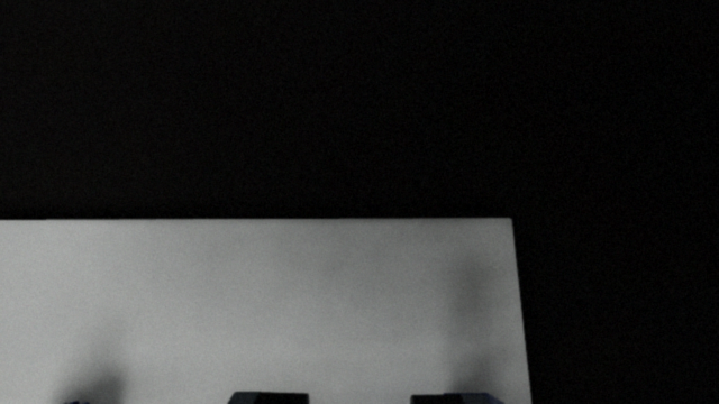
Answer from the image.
Depth check: is pixel column 552, row 97 in front of pixel column 182, row 361 from the camera's point of view? Reply YES or NO.

NO

how far pixel column 478, row 21 from pixel column 182, row 361
[mm]

166 mm

Which has the lower depth value, pixel column 66, row 55 or pixel column 97, row 239?

pixel column 97, row 239

